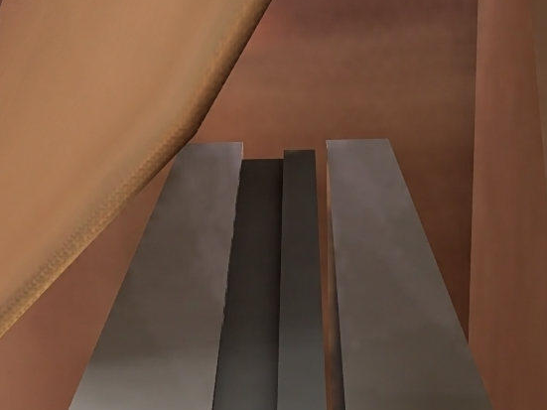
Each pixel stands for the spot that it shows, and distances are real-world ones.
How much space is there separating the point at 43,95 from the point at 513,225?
89mm

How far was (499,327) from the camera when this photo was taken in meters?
0.159

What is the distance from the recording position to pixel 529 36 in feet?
0.509

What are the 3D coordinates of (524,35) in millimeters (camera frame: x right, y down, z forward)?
(37, -25, 163)

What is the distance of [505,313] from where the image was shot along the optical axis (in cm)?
15.2

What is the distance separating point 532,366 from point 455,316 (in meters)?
0.069

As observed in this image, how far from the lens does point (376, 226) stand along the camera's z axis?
0.061m

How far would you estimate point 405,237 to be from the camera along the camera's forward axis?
0.060 metres

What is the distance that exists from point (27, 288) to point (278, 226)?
1.9cm

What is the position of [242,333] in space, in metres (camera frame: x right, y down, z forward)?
(-0.001, 0.006, 0.052)

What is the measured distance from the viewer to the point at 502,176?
0.178 metres

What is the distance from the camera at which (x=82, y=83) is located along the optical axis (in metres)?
0.064

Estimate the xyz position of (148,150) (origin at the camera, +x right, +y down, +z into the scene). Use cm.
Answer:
(-0.5, -0.2, 4.3)

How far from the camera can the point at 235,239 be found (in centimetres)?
6.1

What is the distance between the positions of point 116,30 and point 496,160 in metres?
0.139

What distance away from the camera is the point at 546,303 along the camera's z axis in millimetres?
111

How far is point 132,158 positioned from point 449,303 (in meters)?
0.018
